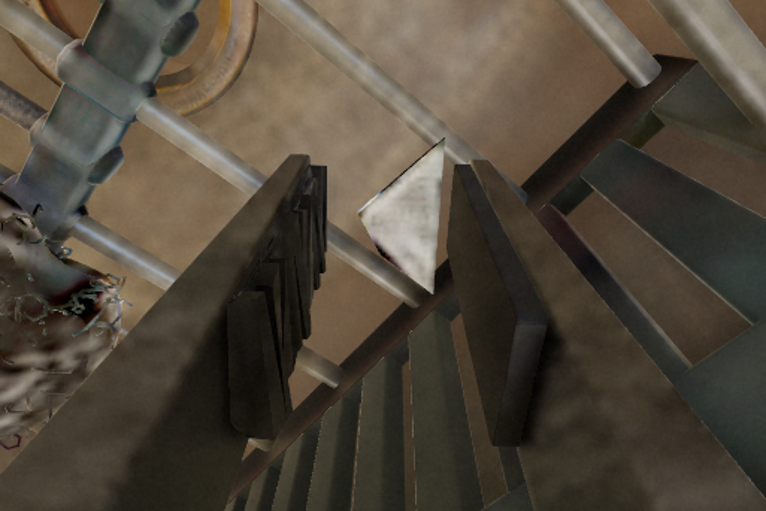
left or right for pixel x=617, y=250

right

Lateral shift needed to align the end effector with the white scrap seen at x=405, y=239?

right by 0.4 centimetres

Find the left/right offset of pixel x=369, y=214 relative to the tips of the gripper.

left by 0.4 centimetres

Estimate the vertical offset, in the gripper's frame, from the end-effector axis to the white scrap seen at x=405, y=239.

down by 1.3 centimetres

